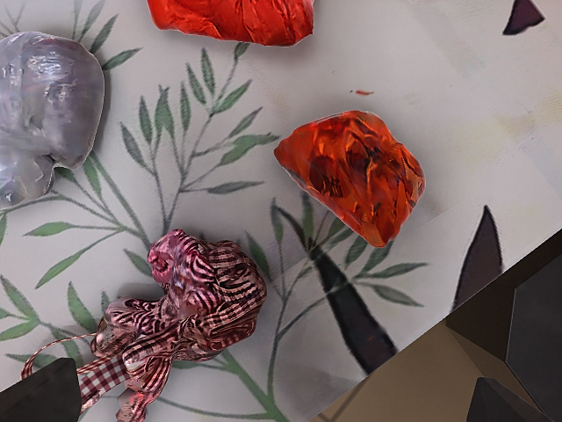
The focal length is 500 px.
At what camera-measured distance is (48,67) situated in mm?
205

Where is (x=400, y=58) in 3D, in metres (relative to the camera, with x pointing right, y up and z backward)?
(0.057, 0.072, -0.239)

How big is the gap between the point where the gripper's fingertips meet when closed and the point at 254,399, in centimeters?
13.6

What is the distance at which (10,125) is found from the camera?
0.197 m

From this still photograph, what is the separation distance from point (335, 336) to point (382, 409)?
2.191 feet

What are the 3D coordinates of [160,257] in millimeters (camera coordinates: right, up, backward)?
(-53, -20, -222)

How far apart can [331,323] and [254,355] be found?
0.039 meters

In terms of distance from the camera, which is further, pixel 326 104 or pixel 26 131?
pixel 326 104

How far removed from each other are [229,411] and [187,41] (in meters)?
0.175

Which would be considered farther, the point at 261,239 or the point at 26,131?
the point at 261,239

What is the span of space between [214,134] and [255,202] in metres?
0.038

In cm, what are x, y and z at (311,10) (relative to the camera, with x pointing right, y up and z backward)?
(1.2, 8.0, -20.0)

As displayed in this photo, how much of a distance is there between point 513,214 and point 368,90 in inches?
3.56

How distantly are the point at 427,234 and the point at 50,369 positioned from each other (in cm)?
18.1

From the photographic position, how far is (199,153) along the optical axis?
0.780 feet

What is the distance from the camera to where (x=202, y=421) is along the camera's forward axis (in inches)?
9.24

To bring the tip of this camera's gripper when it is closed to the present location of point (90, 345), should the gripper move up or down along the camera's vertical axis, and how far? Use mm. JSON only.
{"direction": "down", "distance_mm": 22}

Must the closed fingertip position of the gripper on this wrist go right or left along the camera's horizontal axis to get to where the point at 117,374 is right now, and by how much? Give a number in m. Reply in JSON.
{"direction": "left", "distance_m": 0.064}

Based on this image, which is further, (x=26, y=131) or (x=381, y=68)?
(x=381, y=68)

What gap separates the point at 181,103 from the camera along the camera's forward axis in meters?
0.238

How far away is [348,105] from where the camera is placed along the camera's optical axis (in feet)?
0.783

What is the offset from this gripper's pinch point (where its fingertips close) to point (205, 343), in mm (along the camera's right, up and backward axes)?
(-30, -17, -103)

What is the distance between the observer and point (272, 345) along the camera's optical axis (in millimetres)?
236

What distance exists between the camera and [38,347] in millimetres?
235

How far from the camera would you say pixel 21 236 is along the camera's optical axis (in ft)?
0.776
